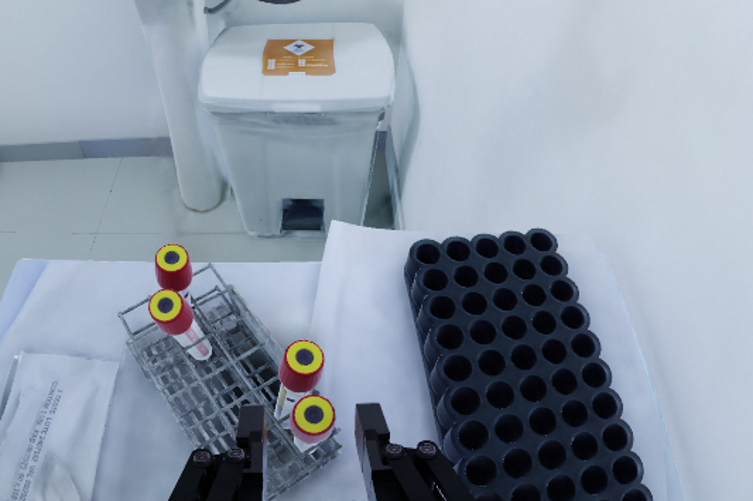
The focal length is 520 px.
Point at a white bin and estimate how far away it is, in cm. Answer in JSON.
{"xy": [283, 85], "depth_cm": 97.9}
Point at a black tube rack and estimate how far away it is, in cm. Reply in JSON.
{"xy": [529, 363], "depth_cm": 24.6}
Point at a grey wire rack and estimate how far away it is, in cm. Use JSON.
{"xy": [264, 347], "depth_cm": 26.0}
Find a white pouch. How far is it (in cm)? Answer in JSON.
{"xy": [81, 439], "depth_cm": 23.1}
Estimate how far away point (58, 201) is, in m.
1.454
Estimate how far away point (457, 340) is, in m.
0.259
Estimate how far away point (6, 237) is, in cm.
135.5
